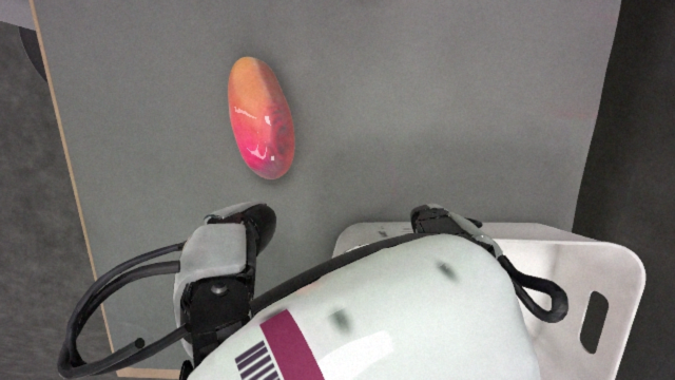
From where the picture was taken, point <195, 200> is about 0.34 metres away.
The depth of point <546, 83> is 0.29 metres.
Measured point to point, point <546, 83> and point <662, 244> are 0.33 metres apart.
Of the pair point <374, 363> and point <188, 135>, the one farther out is point <188, 135>.
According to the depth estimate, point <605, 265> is 0.27 metres from the camera.
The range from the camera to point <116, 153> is 0.33 metres.
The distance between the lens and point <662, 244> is 0.40 metres.
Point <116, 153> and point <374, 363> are 0.39 metres apart.
